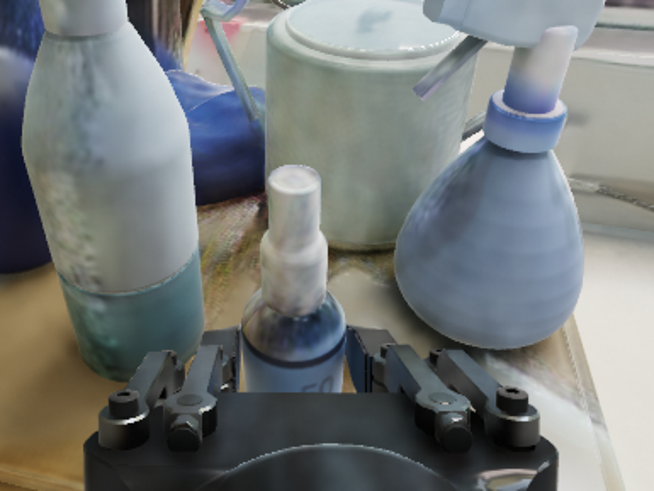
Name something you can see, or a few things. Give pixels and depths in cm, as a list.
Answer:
- spray bottle (495, 259): 27.3 cm

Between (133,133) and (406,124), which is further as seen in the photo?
(406,124)

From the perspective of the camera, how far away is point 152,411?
0.423ft

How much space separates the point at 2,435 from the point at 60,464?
0.032 meters

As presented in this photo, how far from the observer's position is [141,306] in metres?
0.248

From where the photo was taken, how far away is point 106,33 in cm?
19.0

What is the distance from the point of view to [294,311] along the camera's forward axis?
196 mm

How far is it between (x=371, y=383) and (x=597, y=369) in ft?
2.329

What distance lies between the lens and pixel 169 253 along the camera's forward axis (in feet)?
0.790

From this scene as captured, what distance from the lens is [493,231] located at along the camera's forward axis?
0.888 feet

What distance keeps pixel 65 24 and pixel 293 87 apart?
0.496 feet

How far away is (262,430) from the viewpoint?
0.123 metres

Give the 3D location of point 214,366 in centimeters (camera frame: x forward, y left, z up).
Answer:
(14.2, 2.8, -2.9)

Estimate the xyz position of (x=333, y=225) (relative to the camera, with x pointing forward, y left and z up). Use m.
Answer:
(0.358, -0.002, 0.014)

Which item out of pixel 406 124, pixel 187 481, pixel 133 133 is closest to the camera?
pixel 187 481

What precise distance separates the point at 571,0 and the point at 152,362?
0.202 metres

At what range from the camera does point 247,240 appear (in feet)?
1.192

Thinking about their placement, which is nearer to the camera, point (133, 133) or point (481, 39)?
point (133, 133)
